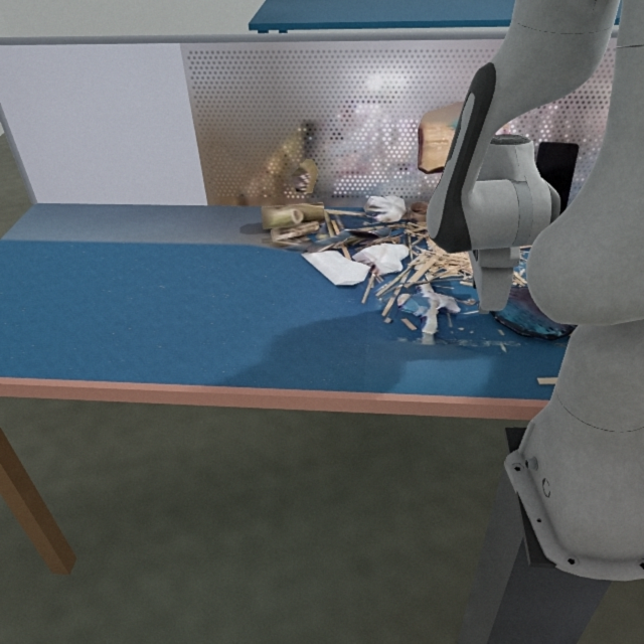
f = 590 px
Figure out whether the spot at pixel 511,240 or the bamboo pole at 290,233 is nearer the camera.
the spot at pixel 511,240
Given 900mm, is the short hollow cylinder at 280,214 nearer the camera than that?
no
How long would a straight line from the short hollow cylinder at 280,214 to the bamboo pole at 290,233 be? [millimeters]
50mm
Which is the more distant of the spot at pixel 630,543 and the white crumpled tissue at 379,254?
the white crumpled tissue at 379,254
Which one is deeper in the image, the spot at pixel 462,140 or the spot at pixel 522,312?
the spot at pixel 522,312
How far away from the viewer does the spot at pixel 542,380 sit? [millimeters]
914mm
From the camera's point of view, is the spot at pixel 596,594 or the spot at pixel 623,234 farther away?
the spot at pixel 596,594
